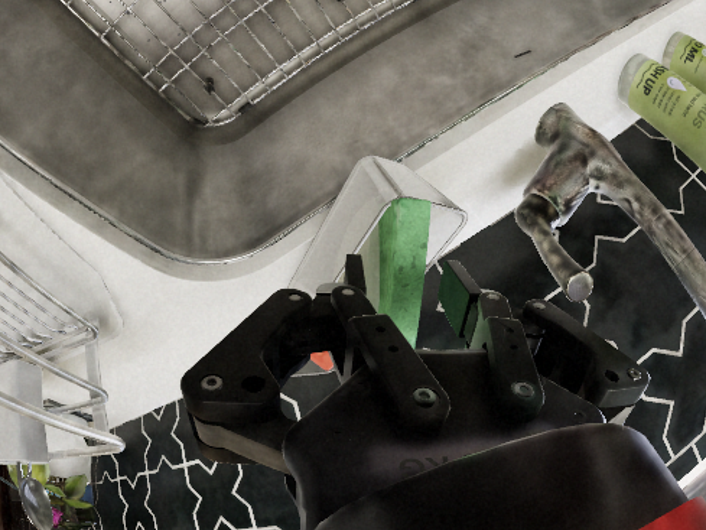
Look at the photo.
[request] What's the camera's distance to the spot at column 650, row 418?
[reply] 20.3 cm.
[request] distance from camera to the silver spoon at column 35, row 490?
[reply] 19.3 cm.
[request] does the spot at column 212, row 158 sit closer to the lens than the taller green soap bottle at column 666, row 90 does
Reply YES or NO.
[reply] NO.
[request] When you look at this picture and think about how far things are from the camera, which would you say is nearer, the spot at column 391, row 332 or the sink faucet at column 569, row 182?
[reply] The spot at column 391, row 332.
[request] Answer this for the image: the spot at column 285, row 371 closer to the camera than the spot at column 441, row 315? Reply YES or NO.
[reply] YES.
[request] What's the camera's distance to the spot at column 563, row 93?
[reply] 24.3 cm.
